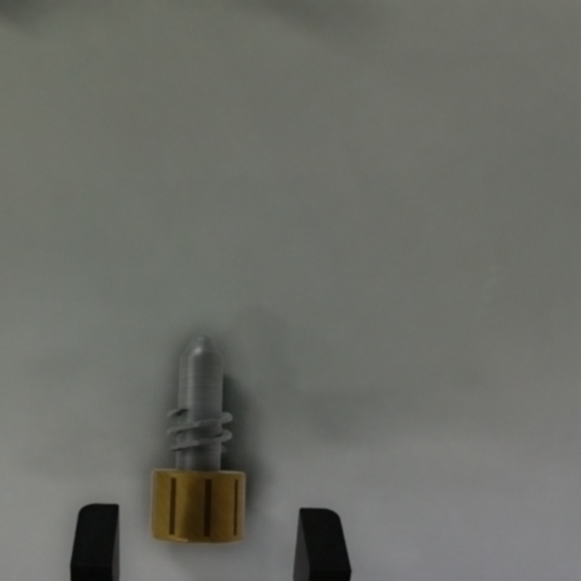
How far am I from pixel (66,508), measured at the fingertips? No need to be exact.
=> About 4 centimetres.
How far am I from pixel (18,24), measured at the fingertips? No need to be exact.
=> About 13 centimetres.
